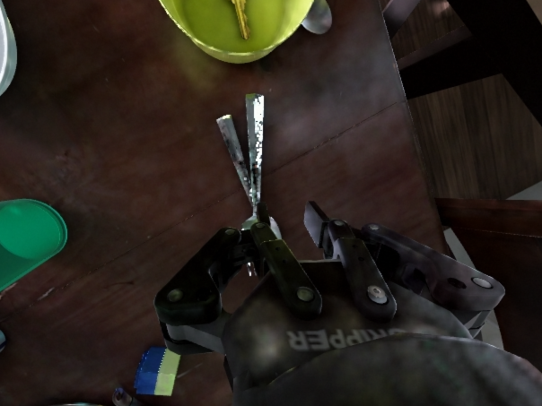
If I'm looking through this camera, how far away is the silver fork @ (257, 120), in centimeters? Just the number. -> 20.0
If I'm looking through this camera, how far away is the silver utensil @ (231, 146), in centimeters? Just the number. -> 19.9
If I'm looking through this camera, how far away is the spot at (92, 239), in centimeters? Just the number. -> 19.6
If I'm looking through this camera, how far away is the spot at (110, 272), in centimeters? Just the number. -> 20.8
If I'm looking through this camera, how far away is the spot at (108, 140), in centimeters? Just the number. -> 18.0
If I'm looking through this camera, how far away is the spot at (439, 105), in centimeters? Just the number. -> 108.8
